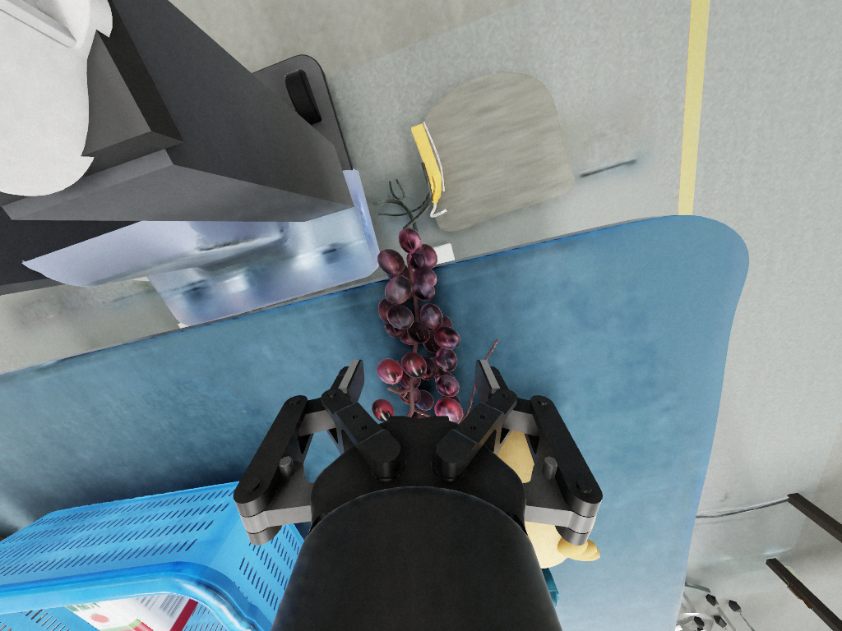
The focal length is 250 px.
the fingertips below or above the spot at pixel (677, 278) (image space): below
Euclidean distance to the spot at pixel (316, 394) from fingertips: 4.6 in
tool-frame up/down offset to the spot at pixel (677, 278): 2.5 in up
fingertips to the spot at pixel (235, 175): 9.7 in
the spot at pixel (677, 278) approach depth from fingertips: 1.1 in
